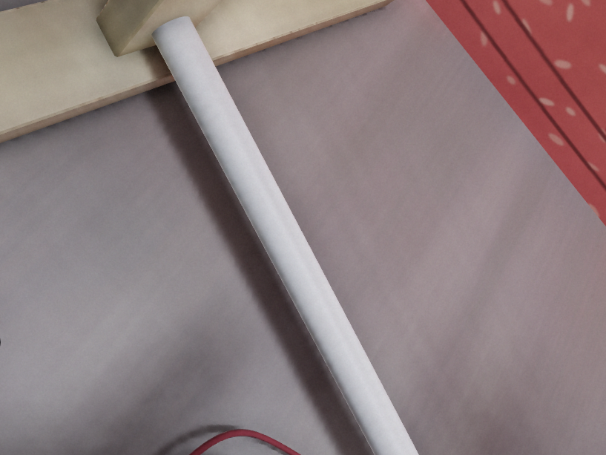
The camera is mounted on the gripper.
Prompt: camera-to-spot at pixel (564, 445) minus camera-to-spot at pixel (292, 161)? (Unit: inches) Just the number.
Response: 1.6

Prompt: Tell me which of the spot at pixel (30, 211) and the spot at pixel (301, 377) sits nearer to the lens.
Response: spot at pixel (30, 211)

Prompt: Tell me which of the spot at pixel (273, 451) and the spot at pixel (373, 154) sits nearer to the lens.
Response: spot at pixel (273, 451)

Prompt: Estimate the distance between the camera and the spot at pixel (299, 258). (Unit: inches) Just the number.
Response: 7.5

